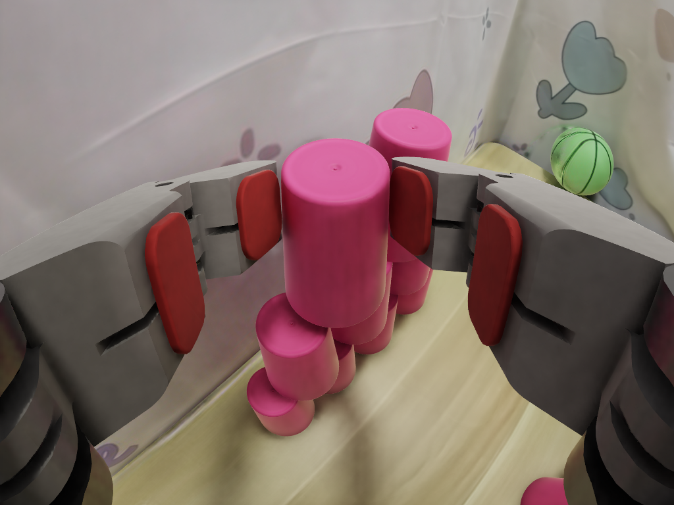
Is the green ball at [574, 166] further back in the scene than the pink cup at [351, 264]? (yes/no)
yes
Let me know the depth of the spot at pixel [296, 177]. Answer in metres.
0.12 metres
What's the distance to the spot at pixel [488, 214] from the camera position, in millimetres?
69 millimetres
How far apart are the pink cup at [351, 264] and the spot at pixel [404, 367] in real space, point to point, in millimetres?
244 millimetres
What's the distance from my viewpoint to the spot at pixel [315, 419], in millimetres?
305 millimetres
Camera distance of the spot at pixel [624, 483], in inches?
1 inch
